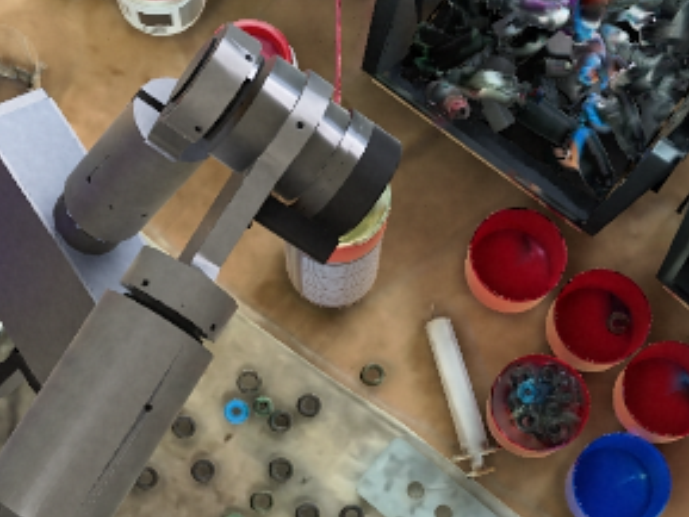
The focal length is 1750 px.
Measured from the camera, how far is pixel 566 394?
98.5 cm

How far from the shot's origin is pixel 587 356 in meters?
1.02

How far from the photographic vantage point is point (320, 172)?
0.73m

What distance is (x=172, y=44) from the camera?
1.06m

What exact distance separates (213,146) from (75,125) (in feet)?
1.07

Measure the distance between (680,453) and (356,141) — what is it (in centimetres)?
37.8

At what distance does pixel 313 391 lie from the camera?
101.6 cm

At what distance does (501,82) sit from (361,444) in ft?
0.73

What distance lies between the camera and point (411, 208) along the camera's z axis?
1042 mm

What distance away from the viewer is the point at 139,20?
103.9 cm

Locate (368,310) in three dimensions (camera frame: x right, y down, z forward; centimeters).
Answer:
(1.4, 3.1, 102.8)

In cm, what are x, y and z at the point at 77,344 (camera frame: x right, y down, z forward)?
(-10.8, 3.5, 71.1)

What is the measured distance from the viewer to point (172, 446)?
3.302ft

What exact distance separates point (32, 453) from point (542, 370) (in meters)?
0.38

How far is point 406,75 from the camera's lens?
102.0 centimetres

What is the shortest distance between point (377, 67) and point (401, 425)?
206 mm

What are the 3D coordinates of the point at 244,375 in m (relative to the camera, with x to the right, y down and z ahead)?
(-0.058, 0.067, 1.011)
